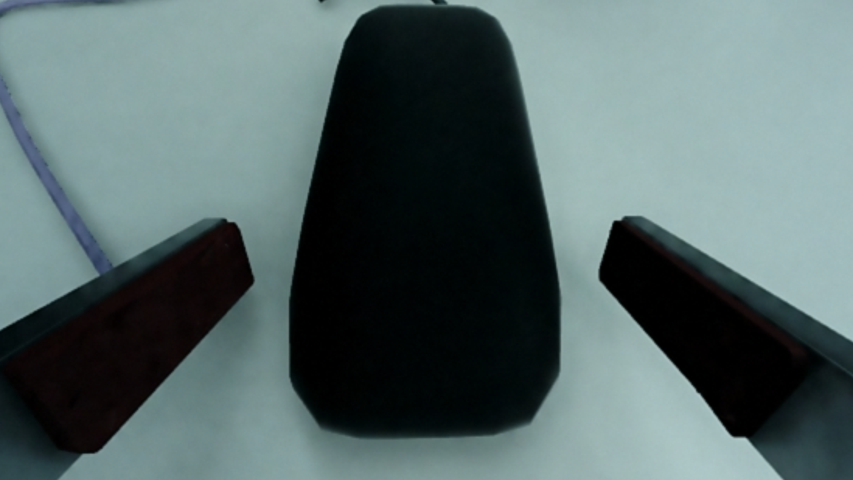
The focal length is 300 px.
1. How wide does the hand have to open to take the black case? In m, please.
0.05
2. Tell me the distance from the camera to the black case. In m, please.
0.06
